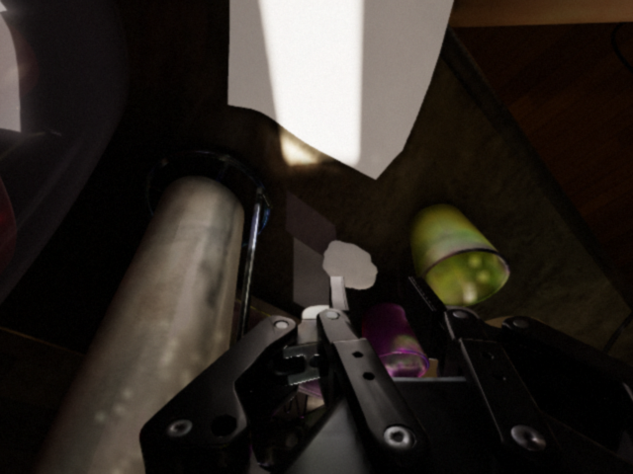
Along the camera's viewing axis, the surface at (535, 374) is 12.1 centimeters out.
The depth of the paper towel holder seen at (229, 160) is 31.0 centimeters.
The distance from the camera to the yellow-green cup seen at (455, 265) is 37.1 centimeters.
